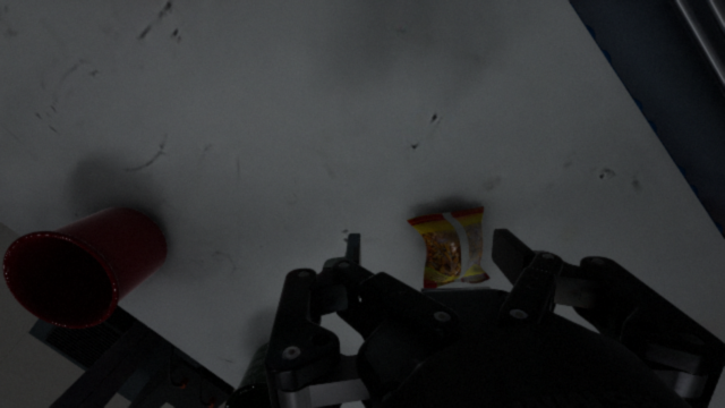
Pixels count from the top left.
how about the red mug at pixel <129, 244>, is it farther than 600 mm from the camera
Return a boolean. false
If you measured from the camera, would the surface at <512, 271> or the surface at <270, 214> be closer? surface at <512, 271>
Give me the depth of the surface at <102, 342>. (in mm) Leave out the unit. 881
